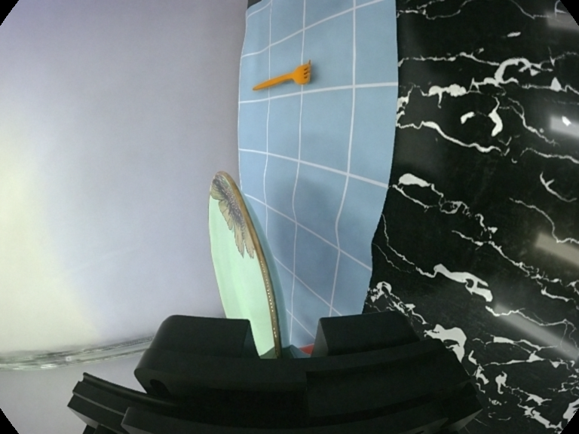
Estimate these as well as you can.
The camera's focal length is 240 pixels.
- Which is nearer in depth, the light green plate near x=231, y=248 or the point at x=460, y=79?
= point at x=460, y=79
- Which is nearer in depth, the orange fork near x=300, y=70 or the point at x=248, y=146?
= orange fork near x=300, y=70
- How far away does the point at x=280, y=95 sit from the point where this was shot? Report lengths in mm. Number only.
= 288
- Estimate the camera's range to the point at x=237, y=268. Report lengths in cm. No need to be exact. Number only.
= 23
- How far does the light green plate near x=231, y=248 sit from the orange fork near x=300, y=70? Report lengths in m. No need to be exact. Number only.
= 0.21
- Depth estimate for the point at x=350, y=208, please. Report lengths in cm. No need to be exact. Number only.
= 22
